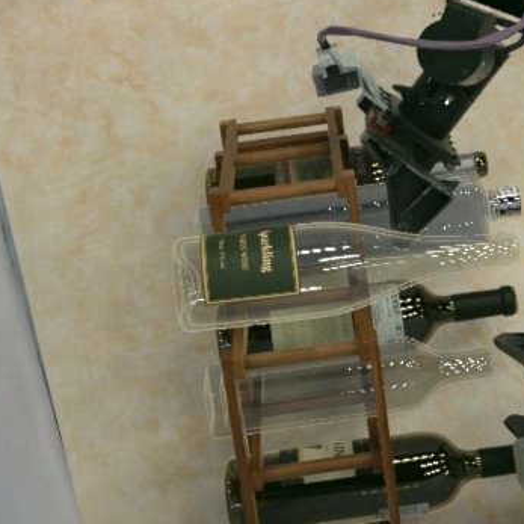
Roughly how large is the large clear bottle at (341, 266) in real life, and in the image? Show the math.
True span: about 29.8 cm
Edge pixels: (173, 286), (519, 247)
Span in the image = sqrt((519 - 173)^2 + (286 - 247)^2) = 348 px
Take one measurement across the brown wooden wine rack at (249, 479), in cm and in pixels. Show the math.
True span: about 13.0 cm
Edge pixels: (232, 437), (386, 413)
Span in the image = sqrt((386 - 232)^2 + (437 - 413)^2) = 156 px
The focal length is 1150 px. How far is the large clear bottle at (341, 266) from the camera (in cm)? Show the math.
Distance = focal length * true span / span in the image = 1150 * 29.8 / 348 = 98.5 cm
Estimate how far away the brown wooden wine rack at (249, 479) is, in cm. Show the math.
Distance = focal length * true span / span in the image = 1150 * 13.0 / 156 = 95.8 cm
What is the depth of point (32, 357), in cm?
118.2
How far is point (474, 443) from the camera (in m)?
1.149
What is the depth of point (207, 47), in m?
1.375
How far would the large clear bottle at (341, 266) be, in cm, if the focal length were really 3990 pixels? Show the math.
Distance = focal length * true span / span in the image = 3990 * 29.8 / 348 = 341.7 cm
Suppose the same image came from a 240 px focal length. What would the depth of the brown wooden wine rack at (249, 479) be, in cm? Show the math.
Distance = focal length * true span / span in the image = 240 * 13.0 / 156 = 20.0 cm
